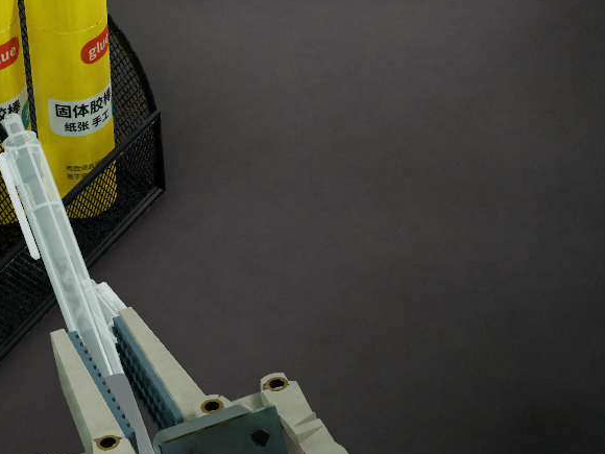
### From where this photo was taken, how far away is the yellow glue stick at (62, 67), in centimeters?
60.7 cm

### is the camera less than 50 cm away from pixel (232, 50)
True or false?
false

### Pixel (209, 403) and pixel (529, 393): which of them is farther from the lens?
pixel (529, 393)

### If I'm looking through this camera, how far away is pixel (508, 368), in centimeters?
62.1 cm

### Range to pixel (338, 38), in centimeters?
77.0 cm

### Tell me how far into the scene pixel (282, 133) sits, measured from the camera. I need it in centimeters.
71.7 cm

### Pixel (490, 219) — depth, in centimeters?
68.3 cm

